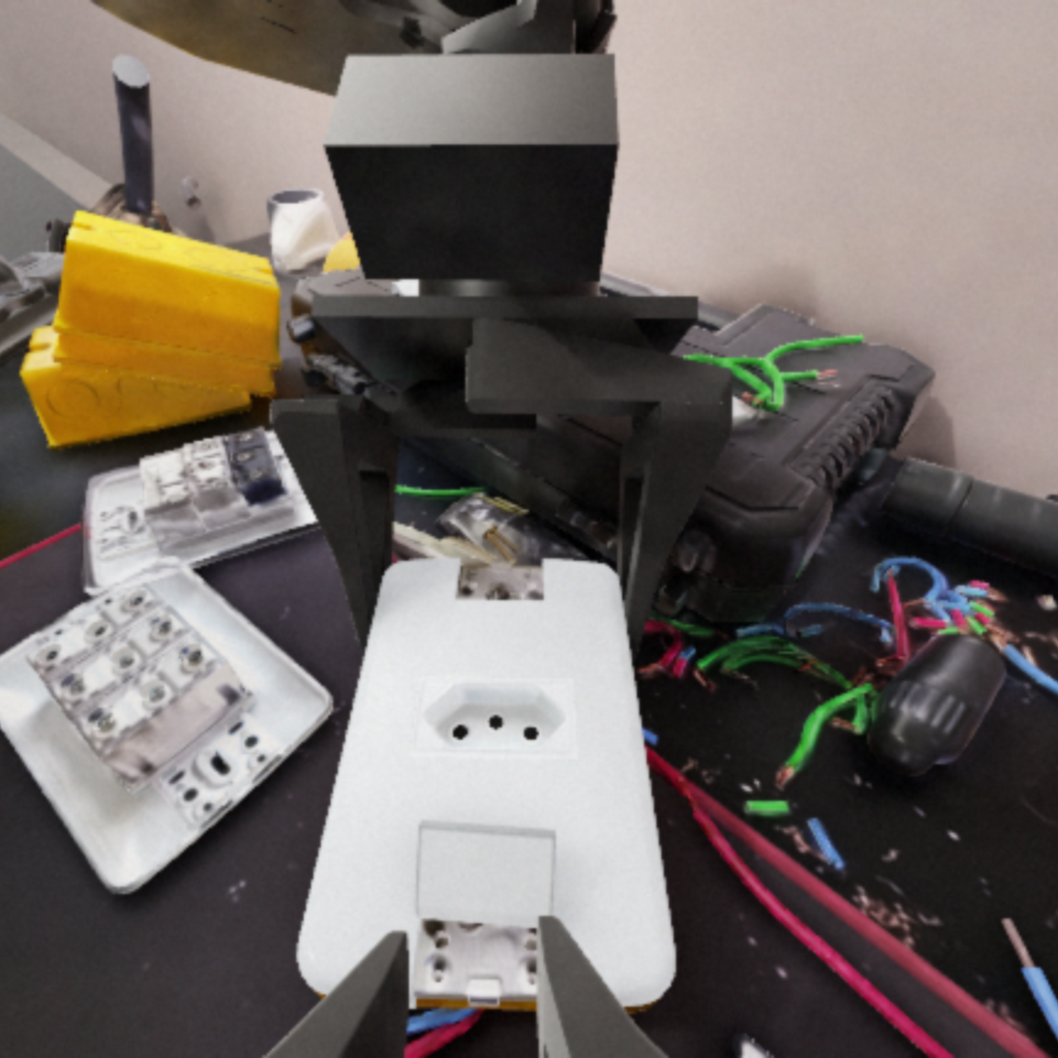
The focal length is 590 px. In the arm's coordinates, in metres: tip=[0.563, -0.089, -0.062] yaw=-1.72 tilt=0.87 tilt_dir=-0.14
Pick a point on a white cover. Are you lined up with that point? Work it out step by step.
White cover: pixel (473, 855)
Where the gripper would land if it went straight down: (481, 999)
Gap right in the image ≈ -0.001 m
Gap up in the image ≈ 0.021 m
Image right, in the arm's axes = (cos(yaw), sin(yaw)) = (cos(-1.72), sin(-1.72)) = (-0.149, -0.989)
Image up, in the arm's axes = (-sin(yaw), cos(yaw)) = (0.989, -0.149)
Move = gap right · image right + gap up · image up = -0.001 · (-0.149, -0.989) + 0.021 · (0.989, -0.149) = (0.021, -0.002) m
New position = tip + move = (0.563, -0.089) + (0.021, -0.002) = (0.584, -0.091) m
Length of the move = √(0.021² + (-0.002)²) = 0.021 m
Lined up (within 0.02 m)? 0.021 ≥ 0.02, so no
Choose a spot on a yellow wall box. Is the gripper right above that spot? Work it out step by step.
Yellow wall box: pixel (91, 415)
Where the gripper would land if it went straight down: (481, 999)
Gap right in the image ≈ -0.227 m
Gap up in the image ≈ 0.259 m
Image right, in the arm's axes = (cos(yaw), sin(yaw)) = (cos(-1.72), sin(-1.72)) = (-0.149, -0.989)
Image up, in the arm's axes = (-sin(yaw), cos(yaw)) = (0.989, -0.149)
Move = gap right · image right + gap up · image up = -0.227 · (-0.149, -0.989) + 0.259 · (0.989, -0.149) = (0.290, 0.186) m
New position = tip + move = (0.563, -0.089) + (0.290, 0.186) = (0.853, 0.097) m
Length of the move = √(0.290² + 0.186²) = 0.345 m
Lined up (within 0.02 m)? 0.345 ≥ 0.02, so no
